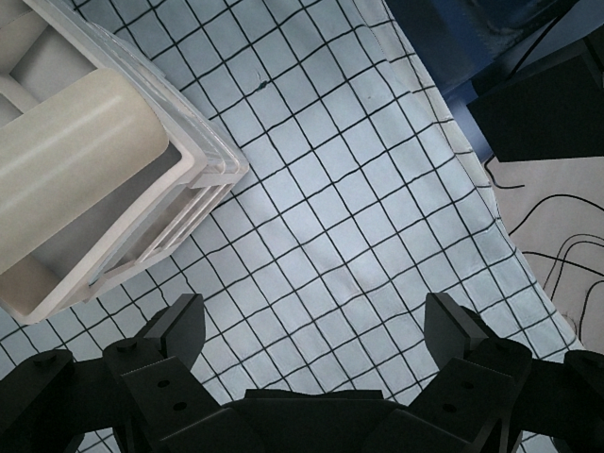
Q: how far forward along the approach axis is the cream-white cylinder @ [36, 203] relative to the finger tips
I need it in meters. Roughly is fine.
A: Around 0.06 meters
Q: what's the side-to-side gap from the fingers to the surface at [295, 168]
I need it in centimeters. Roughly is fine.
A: Left: 2 centimeters
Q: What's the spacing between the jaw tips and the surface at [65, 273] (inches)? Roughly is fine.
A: Around 9 inches
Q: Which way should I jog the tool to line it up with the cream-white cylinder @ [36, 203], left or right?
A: Left
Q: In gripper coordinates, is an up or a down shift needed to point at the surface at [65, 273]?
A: Down
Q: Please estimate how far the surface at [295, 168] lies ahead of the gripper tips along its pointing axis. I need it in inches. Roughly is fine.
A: Around 13 inches
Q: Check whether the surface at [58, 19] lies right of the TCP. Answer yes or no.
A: No
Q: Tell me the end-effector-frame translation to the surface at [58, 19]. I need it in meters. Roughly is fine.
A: Left: 0.18 meters, up: 0.15 meters and forward: 0.14 meters
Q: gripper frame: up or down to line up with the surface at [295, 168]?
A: Up
